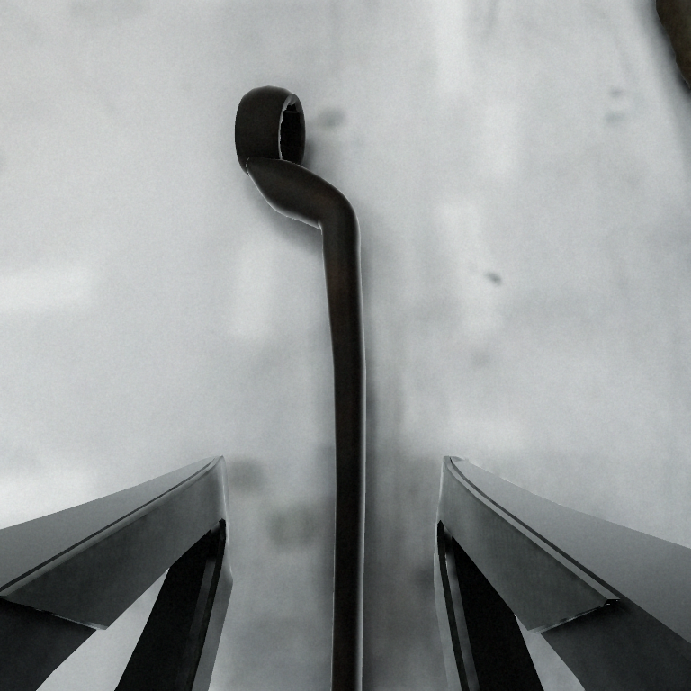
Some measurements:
depth of the point at x=362, y=413	0.11 m
depth of the point at x=369, y=642	0.12 m
depth of the black ring wrench at x=270, y=161	0.12 m
depth of the point at x=444, y=670	0.12 m
depth of the point at x=269, y=126	0.12 m
